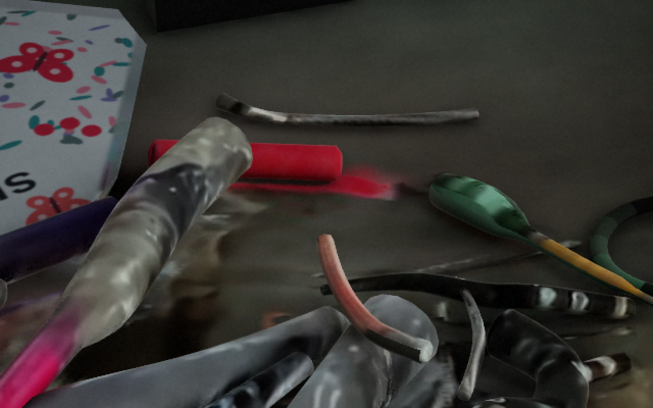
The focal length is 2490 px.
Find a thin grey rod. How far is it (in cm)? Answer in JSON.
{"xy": [421, 118], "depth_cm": 144.2}
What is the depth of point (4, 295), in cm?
124.4
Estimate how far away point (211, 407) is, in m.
1.165
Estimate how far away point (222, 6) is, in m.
1.554
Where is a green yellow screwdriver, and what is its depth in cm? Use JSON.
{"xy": [445, 192], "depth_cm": 135.0}
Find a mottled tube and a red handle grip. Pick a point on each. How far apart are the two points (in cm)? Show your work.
Mottled tube: at (207, 171), depth ≈ 129.6 cm
Red handle grip: at (288, 159), depth ≈ 139.1 cm
Offset in the image plane ≈ 4.1 cm
Depth offset = 139.1 − 129.6 = 9.5 cm
Distance = √(offset in the image plane² + depth offset²) = √(4.1² + 9.5²) = 10.3 cm
